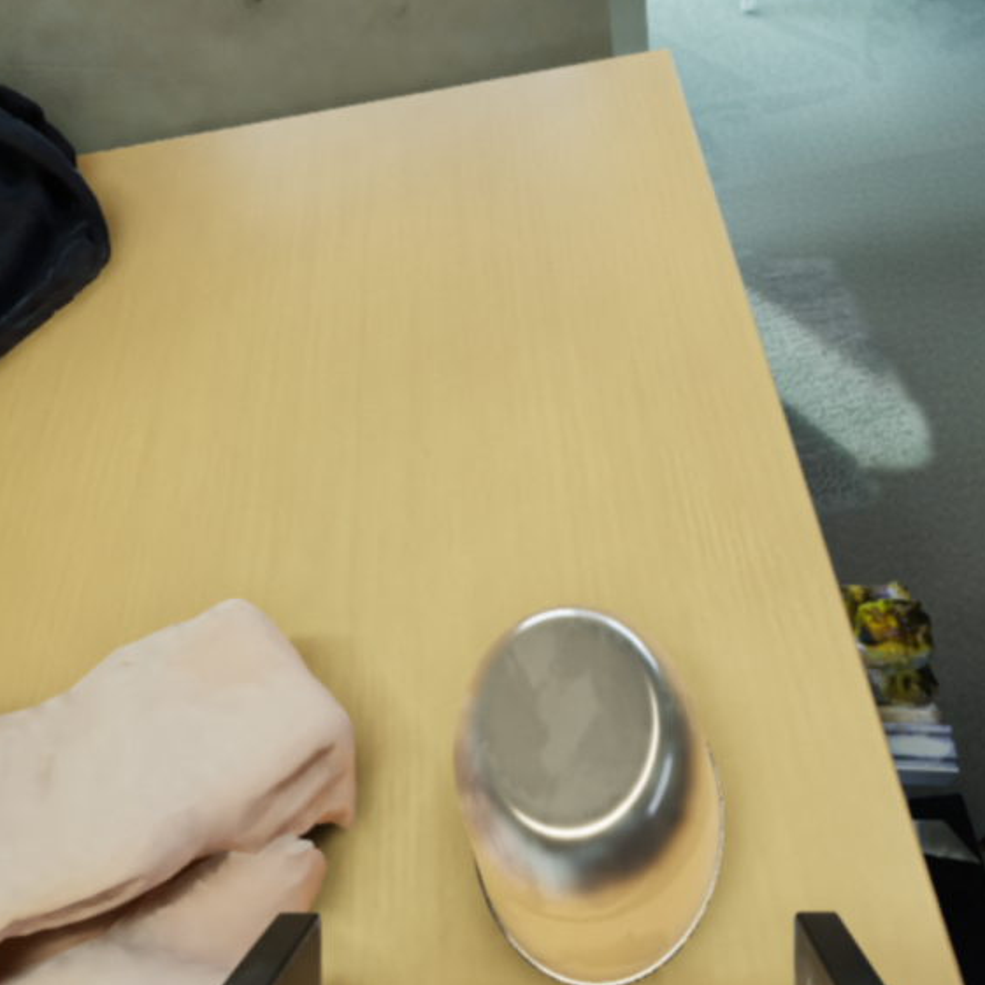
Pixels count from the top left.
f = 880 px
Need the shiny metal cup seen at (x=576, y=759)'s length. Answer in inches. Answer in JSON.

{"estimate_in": 3.9}

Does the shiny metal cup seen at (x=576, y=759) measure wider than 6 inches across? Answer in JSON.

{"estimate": false}

